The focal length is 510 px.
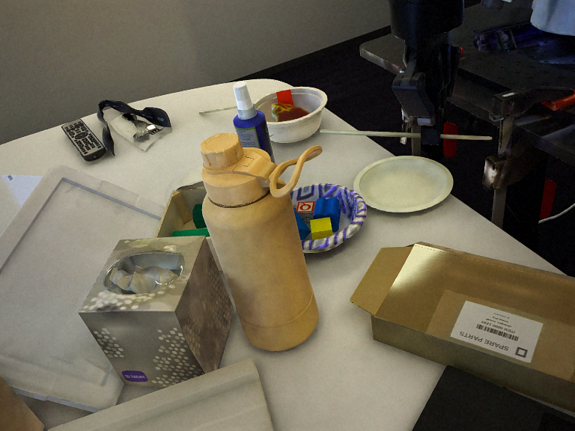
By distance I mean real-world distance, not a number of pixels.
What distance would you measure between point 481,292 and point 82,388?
44.9 centimetres

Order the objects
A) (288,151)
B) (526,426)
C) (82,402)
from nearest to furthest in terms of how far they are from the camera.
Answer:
(526,426), (82,402), (288,151)

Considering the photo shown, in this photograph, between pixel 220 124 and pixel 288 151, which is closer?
pixel 288 151

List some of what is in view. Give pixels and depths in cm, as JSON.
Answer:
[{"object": "tissue box", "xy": [163, 325], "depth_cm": 51.6}, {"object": "chopstick", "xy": [344, 132], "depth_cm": 64.8}, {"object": "white plate", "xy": [418, 185], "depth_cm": 79.7}, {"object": "tan water bottle", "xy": [274, 281], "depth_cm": 52.9}, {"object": "blue block", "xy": [320, 207], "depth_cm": 73.8}]

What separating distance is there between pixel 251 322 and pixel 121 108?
2.807 ft

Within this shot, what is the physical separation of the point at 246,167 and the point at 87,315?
0.23m

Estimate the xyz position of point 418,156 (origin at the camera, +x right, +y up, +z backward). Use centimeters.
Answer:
(22.0, 10.0, -85.3)

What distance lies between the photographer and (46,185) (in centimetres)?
72.1

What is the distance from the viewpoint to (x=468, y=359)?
0.52 metres

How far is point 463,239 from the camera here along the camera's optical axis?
69.0cm

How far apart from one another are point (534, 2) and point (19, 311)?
816 mm

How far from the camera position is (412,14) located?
0.49 m

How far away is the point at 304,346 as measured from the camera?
23.53 inches

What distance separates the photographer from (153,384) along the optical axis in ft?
1.93

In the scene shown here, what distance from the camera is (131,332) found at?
1.743 feet

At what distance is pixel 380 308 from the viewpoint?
563 mm

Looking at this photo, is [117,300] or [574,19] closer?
[117,300]

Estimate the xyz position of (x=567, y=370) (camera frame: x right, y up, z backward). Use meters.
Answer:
(0.256, -0.142, -0.465)
